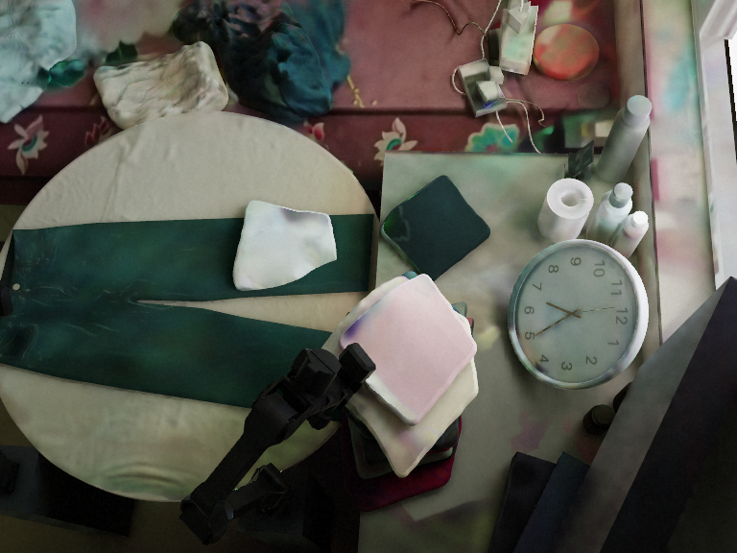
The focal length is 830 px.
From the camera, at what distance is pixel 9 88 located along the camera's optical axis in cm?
222.6

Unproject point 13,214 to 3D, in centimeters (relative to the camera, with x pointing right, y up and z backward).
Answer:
(-104.7, 18.3, -240.5)

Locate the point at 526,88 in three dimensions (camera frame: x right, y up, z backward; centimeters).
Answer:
(41.2, 49.0, -218.0)

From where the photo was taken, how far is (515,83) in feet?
7.179

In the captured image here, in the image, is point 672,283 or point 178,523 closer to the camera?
point 672,283

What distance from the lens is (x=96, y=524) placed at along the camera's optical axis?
86.36 inches

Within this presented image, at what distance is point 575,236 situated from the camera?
1892mm

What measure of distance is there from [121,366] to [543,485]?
0.966m

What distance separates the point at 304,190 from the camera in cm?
204.0

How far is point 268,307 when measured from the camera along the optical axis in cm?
193.0

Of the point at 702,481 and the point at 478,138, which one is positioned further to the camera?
the point at 478,138

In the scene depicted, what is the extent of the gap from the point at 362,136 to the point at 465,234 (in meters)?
0.442

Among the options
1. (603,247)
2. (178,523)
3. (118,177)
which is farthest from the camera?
(178,523)

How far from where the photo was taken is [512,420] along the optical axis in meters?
1.765

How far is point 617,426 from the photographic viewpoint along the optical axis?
4.910ft

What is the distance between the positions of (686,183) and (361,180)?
763 mm

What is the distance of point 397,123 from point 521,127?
12.47 inches
